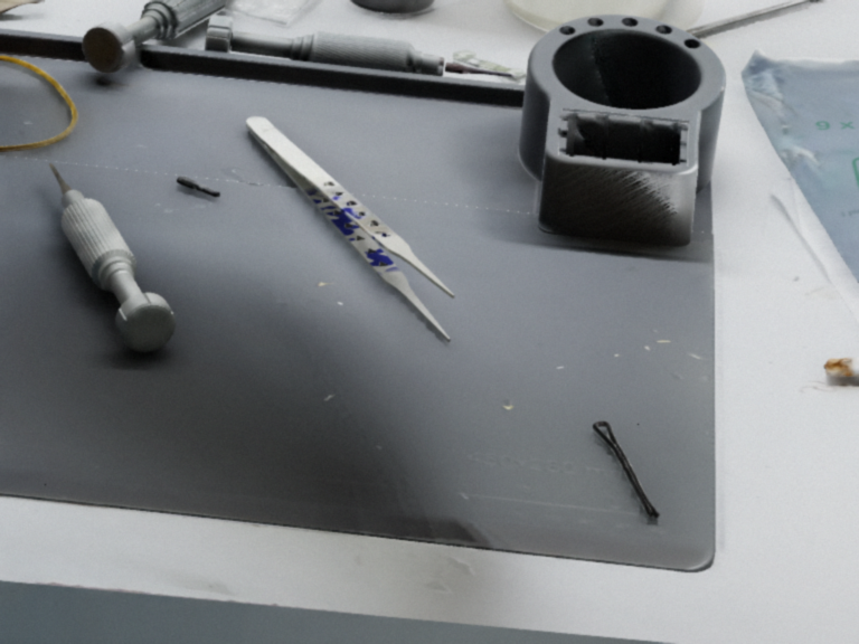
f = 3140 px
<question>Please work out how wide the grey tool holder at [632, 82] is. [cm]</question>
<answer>6.8 cm</answer>
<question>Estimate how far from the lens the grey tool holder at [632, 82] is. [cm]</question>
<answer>111.4 cm</answer>
